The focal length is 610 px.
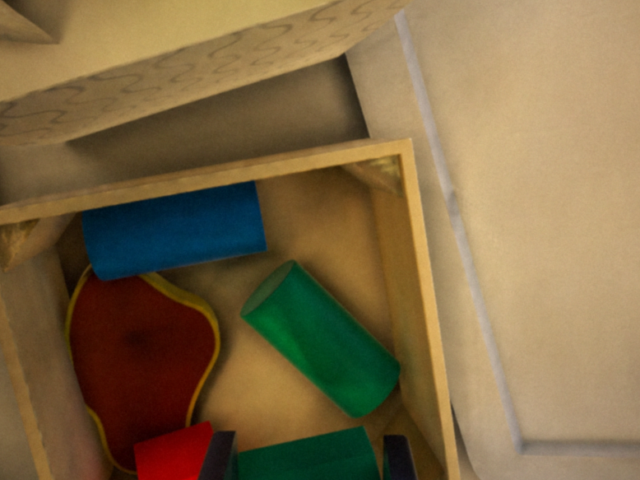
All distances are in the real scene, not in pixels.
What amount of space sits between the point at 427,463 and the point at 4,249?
15.6 cm

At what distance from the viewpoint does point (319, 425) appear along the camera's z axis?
0.841 feet

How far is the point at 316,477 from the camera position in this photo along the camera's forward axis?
6.45 inches

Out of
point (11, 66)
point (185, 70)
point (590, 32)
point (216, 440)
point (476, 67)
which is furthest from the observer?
point (476, 67)

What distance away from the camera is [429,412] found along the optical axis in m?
0.21

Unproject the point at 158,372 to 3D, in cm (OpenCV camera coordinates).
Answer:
(-6.1, 5.0, 23.2)

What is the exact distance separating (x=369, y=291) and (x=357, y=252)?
1.7 cm

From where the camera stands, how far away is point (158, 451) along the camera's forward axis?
224mm

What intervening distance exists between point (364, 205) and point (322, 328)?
5.4cm

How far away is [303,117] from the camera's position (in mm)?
239

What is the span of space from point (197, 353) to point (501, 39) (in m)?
0.16

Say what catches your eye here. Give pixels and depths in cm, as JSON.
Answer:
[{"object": "green cylinder", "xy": [328, 366], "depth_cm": 22.2}]

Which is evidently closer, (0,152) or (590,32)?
(590,32)

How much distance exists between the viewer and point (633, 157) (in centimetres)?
19.5

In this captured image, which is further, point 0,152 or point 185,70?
point 0,152

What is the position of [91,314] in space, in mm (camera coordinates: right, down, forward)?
(-82, 27, 221)

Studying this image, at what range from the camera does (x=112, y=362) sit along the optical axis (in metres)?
0.23

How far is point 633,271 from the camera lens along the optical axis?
0.21m
